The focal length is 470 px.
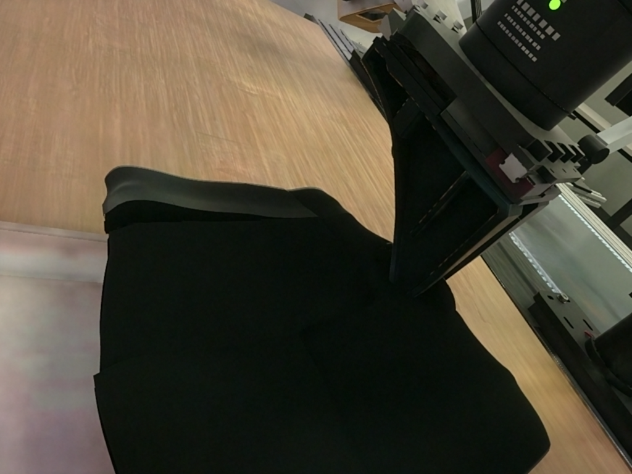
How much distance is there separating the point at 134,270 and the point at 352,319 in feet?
0.34

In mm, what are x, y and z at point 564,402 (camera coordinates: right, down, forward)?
(229, 152, 436)

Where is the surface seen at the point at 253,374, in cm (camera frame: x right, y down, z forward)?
(-2.5, 5.4, 18.6)

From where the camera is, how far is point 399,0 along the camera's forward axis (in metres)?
0.22

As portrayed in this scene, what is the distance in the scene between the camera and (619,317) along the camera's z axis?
672mm

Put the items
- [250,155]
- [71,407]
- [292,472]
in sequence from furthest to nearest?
[250,155] > [71,407] > [292,472]

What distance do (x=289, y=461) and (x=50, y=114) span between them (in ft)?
1.06

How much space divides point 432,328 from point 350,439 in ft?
0.23

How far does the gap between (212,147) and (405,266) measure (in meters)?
0.27

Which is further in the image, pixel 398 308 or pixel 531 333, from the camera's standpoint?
pixel 531 333

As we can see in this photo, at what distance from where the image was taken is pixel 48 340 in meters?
0.23

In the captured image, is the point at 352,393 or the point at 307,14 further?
the point at 307,14

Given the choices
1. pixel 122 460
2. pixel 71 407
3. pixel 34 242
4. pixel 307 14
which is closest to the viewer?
pixel 122 460

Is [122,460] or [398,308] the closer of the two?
[122,460]

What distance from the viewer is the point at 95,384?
6.06 inches

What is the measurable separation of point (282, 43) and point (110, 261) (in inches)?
27.77

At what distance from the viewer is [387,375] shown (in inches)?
8.32

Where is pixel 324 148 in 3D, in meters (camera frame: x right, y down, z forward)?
(0.011, -0.108, 0.575)

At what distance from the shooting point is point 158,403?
0.499 ft

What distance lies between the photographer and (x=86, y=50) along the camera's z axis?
45.7 cm

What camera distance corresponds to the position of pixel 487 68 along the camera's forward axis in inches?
7.47

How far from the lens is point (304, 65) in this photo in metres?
0.77

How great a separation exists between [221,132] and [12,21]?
207 mm
